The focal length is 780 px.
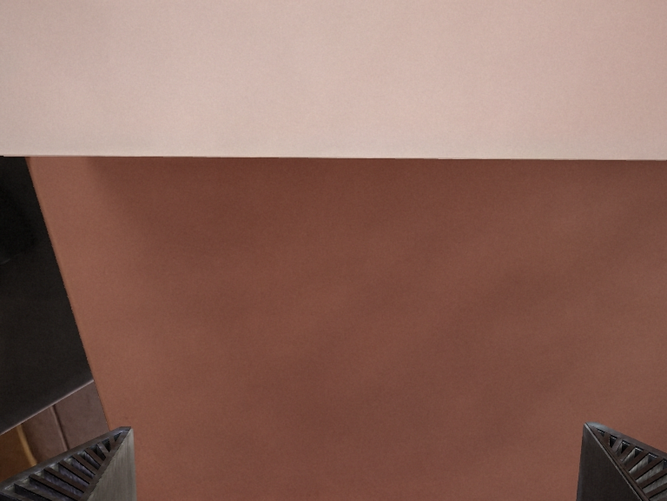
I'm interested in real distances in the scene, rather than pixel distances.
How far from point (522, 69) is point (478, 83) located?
0.014 m

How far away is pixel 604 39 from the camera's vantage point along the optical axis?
0.233 metres

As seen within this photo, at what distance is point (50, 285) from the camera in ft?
3.633

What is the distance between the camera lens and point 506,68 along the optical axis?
0.771 feet

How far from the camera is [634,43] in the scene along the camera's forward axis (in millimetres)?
234

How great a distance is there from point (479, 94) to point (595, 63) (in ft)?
0.117

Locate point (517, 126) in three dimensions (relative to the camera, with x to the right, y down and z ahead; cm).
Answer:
(5.6, -3.8, 23.9)

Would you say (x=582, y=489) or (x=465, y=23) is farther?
(x=465, y=23)

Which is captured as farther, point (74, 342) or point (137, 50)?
point (74, 342)

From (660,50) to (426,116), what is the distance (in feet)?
0.237

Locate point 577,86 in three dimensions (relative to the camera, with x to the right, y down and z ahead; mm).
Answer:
(74, -49, 236)

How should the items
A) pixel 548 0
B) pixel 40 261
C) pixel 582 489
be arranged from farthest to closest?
1. pixel 40 261
2. pixel 548 0
3. pixel 582 489

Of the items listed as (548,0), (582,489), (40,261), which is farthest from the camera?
(40,261)

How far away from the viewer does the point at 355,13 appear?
0.760 feet

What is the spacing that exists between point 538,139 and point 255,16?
93 millimetres

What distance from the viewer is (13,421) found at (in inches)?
45.62

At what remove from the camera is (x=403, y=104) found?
0.778 feet

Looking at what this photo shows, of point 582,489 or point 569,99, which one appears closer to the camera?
point 582,489

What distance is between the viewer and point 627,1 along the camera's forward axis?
0.231 meters

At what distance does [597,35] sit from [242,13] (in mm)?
106

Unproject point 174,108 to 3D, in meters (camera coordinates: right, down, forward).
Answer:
(-0.048, -0.043, 0.237)

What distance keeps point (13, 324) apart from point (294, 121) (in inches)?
39.29

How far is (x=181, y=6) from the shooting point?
231 mm
